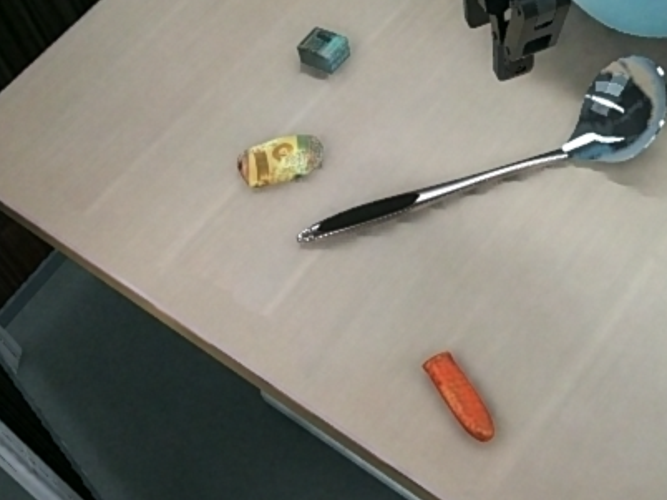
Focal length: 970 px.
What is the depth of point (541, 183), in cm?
67.1
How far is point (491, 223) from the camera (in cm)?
66.2
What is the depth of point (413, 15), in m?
0.799
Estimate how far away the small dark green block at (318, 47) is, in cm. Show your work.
Real span ~ 3.8 cm
Edge pixels: (302, 41), (346, 59)
Span in pixels = sqrt((346 - 302)**2 + (59 - 41)**2) = 48 px
Distance from the camera = focal length * real span / span in pixels = 970 * 3.8 / 48 = 76.8 cm
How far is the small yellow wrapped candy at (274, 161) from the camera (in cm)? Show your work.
Real span ~ 6.6 cm
Edge pixels: (239, 170), (323, 149)
Span in pixels = sqrt((323 - 239)**2 + (170 - 149)**2) = 87 px
Distance from the camera = focal length * real span / span in pixels = 970 * 6.6 / 87 = 73.6 cm
